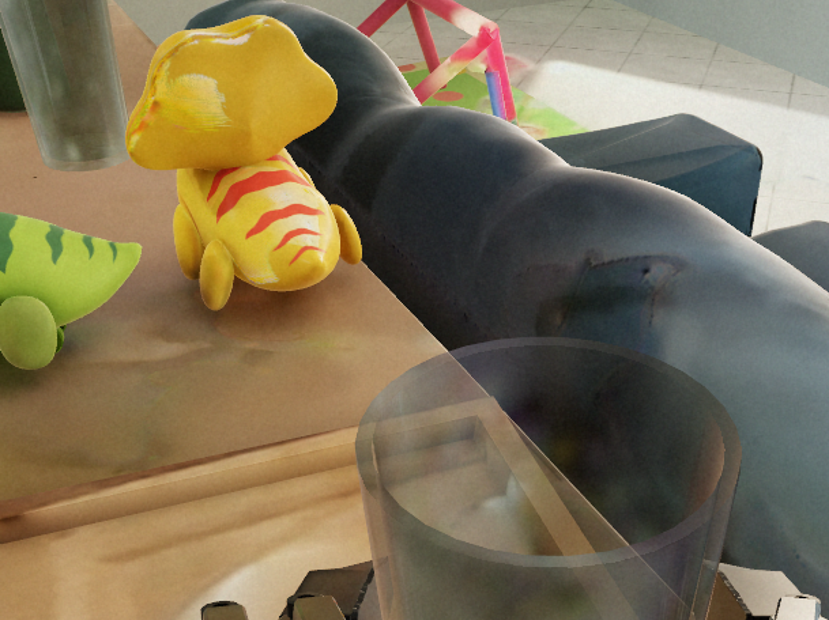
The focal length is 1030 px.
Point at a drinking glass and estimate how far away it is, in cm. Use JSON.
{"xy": [554, 541], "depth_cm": 24.3}
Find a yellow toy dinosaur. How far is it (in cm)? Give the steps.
Pixel: (188, 125)
Edges: (208, 28), (275, 290)
Apparent span = √((275 − 208)² + (290 − 28)²) = 270 px
True span ≈ 12.3 cm
Distance = focal length × true span ÷ apparent span = 1030 × 12.3 ÷ 270 = 46.9 cm
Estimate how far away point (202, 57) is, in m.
0.474
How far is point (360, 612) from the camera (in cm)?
17.7
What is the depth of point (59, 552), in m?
0.371
